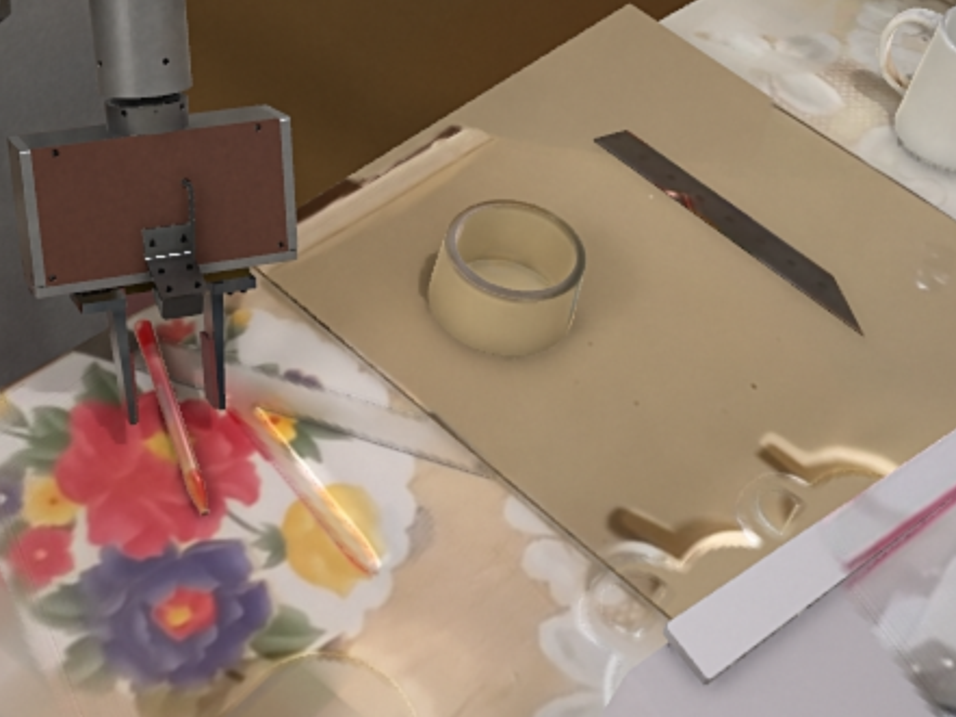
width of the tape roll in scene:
9.1 cm
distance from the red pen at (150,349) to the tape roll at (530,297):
23.4 cm
